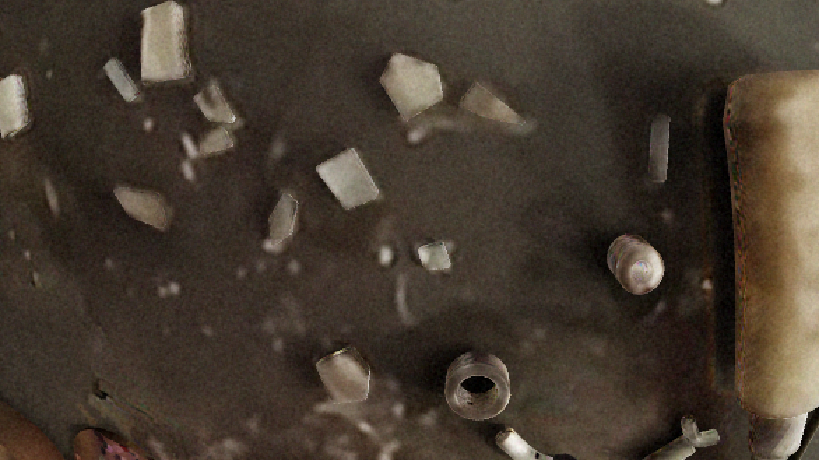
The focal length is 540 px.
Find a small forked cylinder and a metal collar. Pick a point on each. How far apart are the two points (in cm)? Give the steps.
Small forked cylinder: pixel (663, 455), depth: about 13.5 cm
Metal collar: pixel (474, 401), depth: about 13.1 cm
Difference in the image plane: about 5.7 cm
Depth difference = 13.5 - 13.1 = 0.4 cm
Distance = sqrt(difference in the image plane^2 + depth difference^2) = sqrt(5.7^2 + 0.4^2) = 5.7 cm
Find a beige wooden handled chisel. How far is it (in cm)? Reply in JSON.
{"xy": [804, 260], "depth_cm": 9.9}
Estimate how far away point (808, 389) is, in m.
0.106
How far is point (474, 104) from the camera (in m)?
0.118
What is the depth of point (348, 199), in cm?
12.1
